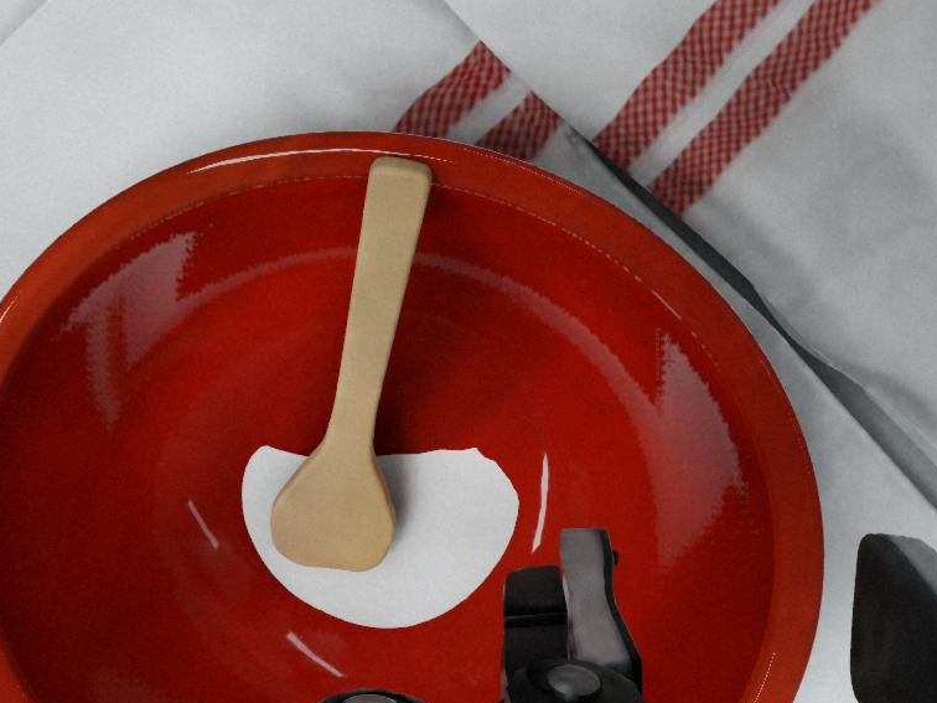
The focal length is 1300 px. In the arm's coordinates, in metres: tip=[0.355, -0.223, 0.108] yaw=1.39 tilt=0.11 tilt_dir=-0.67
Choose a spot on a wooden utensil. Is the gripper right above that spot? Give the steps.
Wooden utensil: at (338, 495)
Going straight down, the gripper lands at: (669, 370)
Gap right in the image: about -0.063 m
Gap up in the image: about -0.037 m
Image right, in the arm's axes = (cos(yaw), sin(yaw)) = (cos(1.39), sin(1.39)) = (0.180, 0.984)
Image up, in the arm's axes = (-sin(yaw), cos(yaw)) = (-0.984, 0.180)
Move = gap right * image right + gap up * image up = -0.063 * (0.180, 0.984) + (-0.037) * (-0.984, 0.180) = (0.025, -0.069) m
New position = tip + move = (0.355, -0.223) + (0.025, -0.069) = (0.380, -0.292) m
Distance to move = sqrt(0.025^2 + (-0.069)^2) = 0.073 m
Lined up (within 0.02 m)? 0.073 >= 0.02, so no
